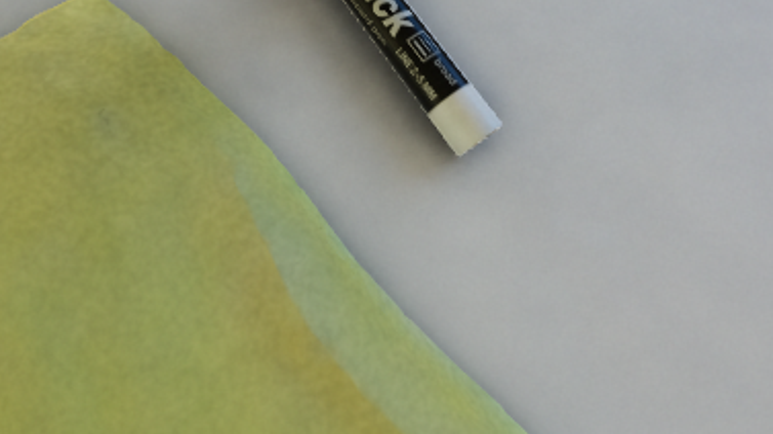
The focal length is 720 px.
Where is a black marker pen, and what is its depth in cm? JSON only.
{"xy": [458, 129], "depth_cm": 23.6}
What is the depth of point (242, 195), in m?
0.216
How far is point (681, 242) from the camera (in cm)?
25.5
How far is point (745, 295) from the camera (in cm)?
25.2
